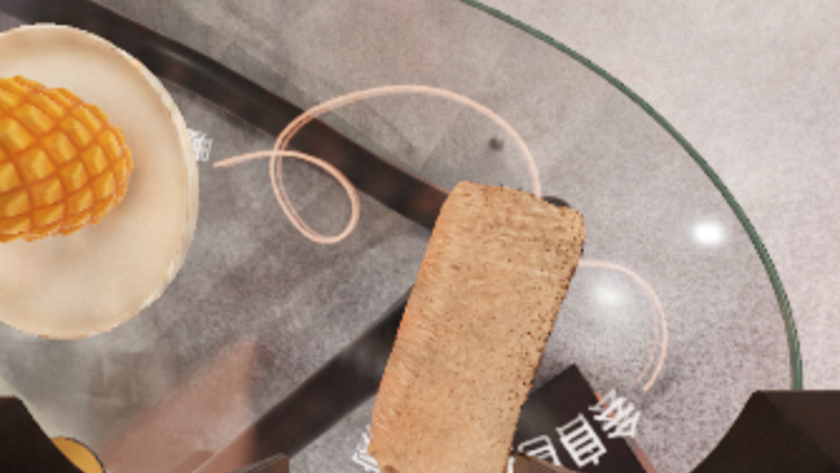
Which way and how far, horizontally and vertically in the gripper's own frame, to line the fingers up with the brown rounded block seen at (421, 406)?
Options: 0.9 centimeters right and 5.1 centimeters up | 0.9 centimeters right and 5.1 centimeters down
0.9 centimeters right and 5.1 centimeters down
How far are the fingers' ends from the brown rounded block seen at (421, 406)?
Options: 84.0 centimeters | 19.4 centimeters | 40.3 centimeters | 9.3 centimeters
9.3 centimeters
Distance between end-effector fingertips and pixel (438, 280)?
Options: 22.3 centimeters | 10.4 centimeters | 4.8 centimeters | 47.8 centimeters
10.4 centimeters
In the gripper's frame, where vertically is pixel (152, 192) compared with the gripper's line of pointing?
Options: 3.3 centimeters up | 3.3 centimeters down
3.3 centimeters up
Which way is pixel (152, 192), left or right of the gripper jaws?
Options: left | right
left
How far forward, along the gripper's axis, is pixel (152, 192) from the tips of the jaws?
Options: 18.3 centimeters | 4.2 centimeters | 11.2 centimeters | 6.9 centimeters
18.3 centimeters
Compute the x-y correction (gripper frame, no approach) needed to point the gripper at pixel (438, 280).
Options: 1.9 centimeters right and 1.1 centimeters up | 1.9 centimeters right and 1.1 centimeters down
1.9 centimeters right and 1.1 centimeters up
